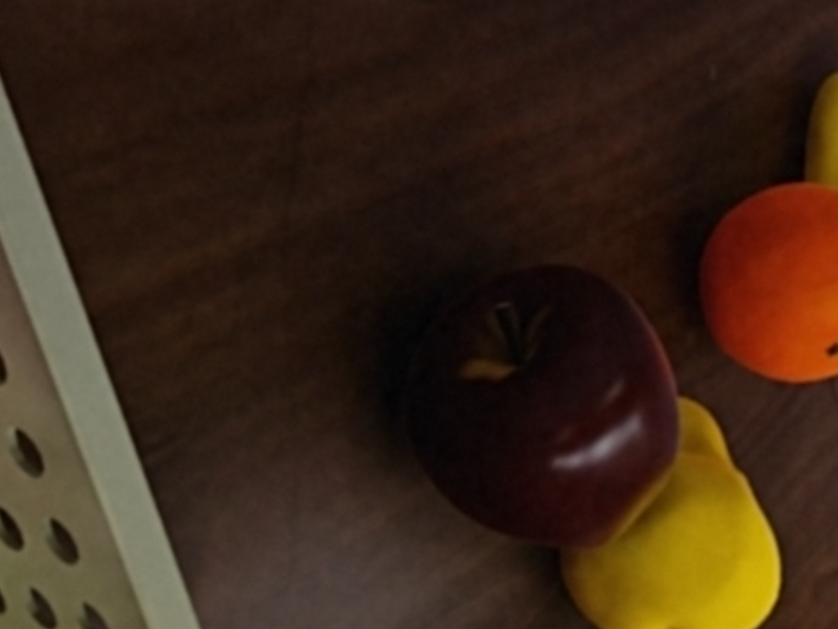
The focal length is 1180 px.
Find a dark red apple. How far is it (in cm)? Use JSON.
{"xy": [514, 445], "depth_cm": 28.3}
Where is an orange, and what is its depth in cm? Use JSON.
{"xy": [815, 246], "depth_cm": 39.8}
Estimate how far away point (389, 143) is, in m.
0.318
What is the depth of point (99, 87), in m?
0.252
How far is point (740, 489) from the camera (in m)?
0.360
